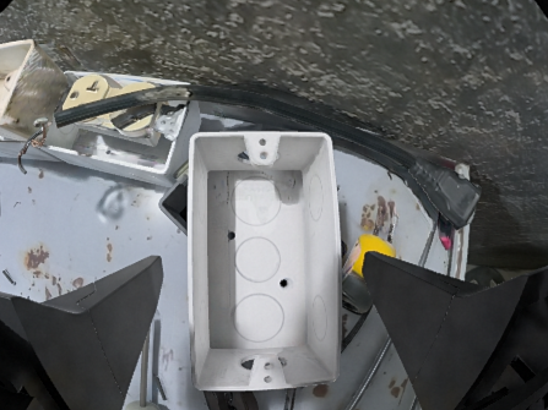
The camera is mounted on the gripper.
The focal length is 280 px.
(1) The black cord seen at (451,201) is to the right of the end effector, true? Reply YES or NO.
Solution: YES
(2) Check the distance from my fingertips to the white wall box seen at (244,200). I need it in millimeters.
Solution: Estimated at 52 mm.
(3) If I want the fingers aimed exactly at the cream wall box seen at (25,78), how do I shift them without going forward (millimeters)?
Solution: Move the gripper 136 mm to the left and 91 mm up.
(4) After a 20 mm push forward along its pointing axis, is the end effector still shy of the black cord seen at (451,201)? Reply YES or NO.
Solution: YES
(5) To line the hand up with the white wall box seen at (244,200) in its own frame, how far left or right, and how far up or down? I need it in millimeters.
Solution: Aligning the claw with the white wall box seen at (244,200) in gripper coordinates takes 8 mm to the left and 14 mm up.
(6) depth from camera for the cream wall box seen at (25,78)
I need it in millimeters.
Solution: Its depth is about 122 mm.
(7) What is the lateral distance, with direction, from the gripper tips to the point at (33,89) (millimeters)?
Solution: Just about 137 mm to the left.
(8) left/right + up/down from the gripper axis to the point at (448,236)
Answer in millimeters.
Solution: Aligning the claw with the point at (448,236) in the gripper frame takes 164 mm to the right and 25 mm down.
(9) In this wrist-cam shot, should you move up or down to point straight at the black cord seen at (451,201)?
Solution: Up, as the camera sees it.
